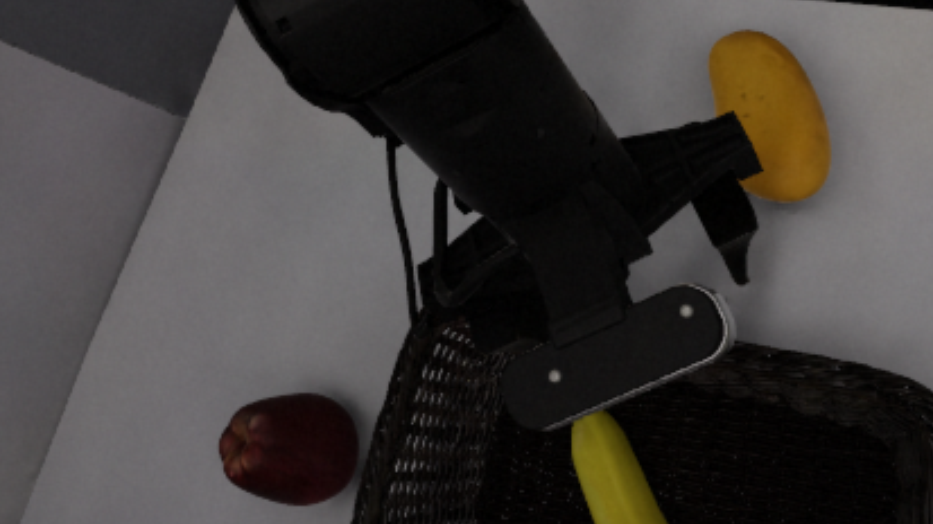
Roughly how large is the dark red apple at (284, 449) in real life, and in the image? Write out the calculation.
Real size ≈ 8.6 cm
Edge pixels: (219, 449), (359, 449)
Apparent size = 359 − 219 = 140 px
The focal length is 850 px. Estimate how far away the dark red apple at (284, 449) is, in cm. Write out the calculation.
Depth = focal length × real size ÷ apparent size = 850 × 8.6 ÷ 140 = 52.2 cm
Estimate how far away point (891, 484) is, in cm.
42.6
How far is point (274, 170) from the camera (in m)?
0.70
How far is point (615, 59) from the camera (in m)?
0.60
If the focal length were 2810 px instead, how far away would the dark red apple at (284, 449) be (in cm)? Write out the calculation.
Depth = focal length × real size ÷ apparent size = 2810 × 8.6 ÷ 140 = 172.6 cm
